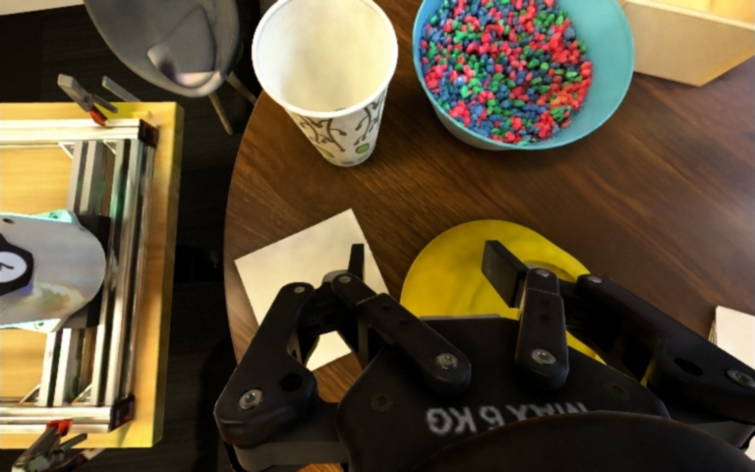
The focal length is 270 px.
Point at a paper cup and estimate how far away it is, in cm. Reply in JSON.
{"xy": [331, 45], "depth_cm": 20.8}
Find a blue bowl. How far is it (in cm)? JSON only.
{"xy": [614, 57], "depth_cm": 22.6}
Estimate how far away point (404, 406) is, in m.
0.067
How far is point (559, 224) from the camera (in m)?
0.266
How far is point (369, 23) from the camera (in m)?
0.181
